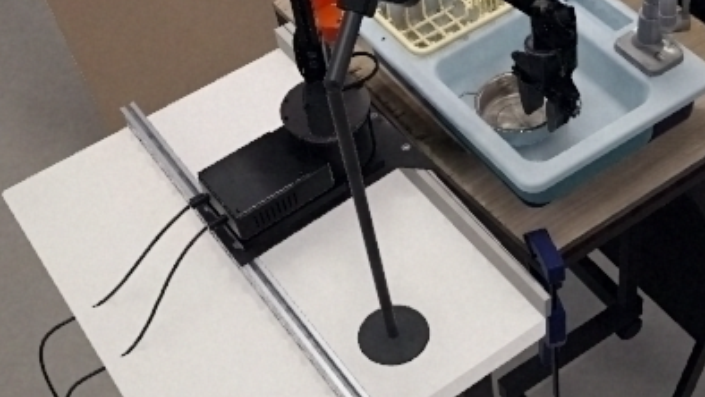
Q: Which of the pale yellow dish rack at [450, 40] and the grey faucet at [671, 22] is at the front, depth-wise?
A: The grey faucet, I think.
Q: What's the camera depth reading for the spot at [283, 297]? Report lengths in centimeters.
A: Roughly 110.2 cm.
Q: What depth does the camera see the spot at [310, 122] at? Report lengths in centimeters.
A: Roughly 110.1 cm.
